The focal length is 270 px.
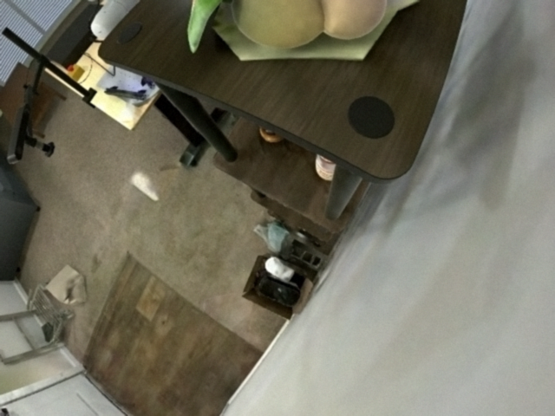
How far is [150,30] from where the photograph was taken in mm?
186

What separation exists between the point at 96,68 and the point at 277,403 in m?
1.687

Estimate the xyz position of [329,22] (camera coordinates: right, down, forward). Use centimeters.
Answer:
(2.9, -10.6, 12.7)

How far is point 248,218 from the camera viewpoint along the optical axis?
1.608 metres

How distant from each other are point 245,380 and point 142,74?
5.481ft

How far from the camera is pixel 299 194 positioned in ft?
1.642

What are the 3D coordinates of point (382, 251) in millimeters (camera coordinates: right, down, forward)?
(216, 90, 521)

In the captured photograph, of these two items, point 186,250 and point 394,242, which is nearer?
point 394,242

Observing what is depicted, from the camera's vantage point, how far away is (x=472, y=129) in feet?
1.099

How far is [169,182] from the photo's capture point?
1.696 m

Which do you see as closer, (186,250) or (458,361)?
(458,361)

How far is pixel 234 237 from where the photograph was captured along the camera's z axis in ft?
5.255

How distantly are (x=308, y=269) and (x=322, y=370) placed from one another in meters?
1.129

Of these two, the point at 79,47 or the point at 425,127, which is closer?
the point at 425,127

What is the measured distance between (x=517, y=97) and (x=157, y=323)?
6.484 ft

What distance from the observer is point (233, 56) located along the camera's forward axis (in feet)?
0.543

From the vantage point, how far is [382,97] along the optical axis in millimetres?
147
